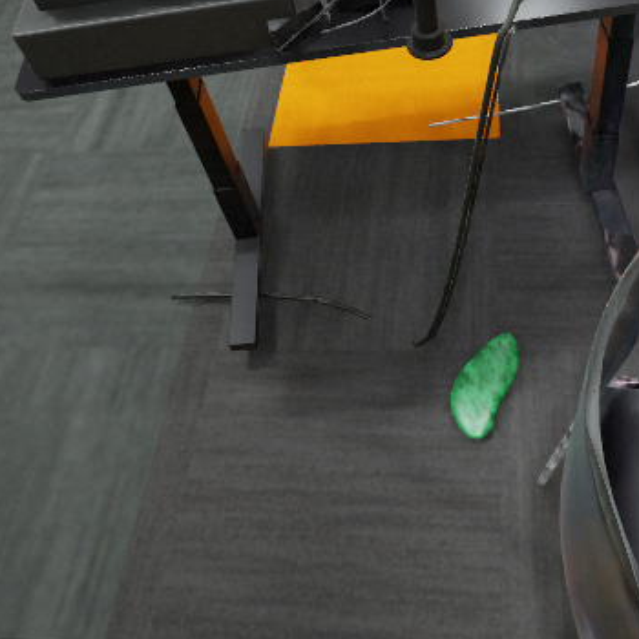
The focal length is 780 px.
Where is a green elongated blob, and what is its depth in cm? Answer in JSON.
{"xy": [495, 358], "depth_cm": 156.8}
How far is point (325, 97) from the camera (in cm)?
215.3
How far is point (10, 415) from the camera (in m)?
1.654
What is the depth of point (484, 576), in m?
1.345
